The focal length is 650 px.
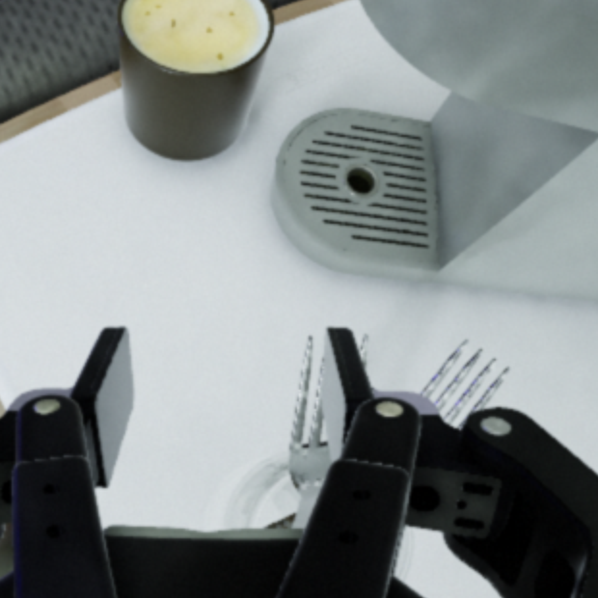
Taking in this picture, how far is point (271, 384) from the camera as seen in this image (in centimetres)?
37.8

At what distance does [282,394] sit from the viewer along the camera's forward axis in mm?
378

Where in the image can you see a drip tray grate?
(359, 180)

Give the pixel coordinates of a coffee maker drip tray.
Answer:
(294, 222)

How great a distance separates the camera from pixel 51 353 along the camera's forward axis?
1.161ft

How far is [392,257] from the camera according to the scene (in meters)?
0.390

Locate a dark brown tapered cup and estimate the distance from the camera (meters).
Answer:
[188,85], 0.322 meters

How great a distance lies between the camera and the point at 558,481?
0.305 feet

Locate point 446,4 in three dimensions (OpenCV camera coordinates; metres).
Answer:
(0.049, -0.095, 0.192)

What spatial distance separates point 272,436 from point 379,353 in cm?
8.4

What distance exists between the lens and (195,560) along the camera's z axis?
80mm

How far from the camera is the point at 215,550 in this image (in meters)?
0.082

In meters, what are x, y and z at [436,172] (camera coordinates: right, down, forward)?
(0.092, -0.083, 0.417)

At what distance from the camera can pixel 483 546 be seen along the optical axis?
11.1 cm
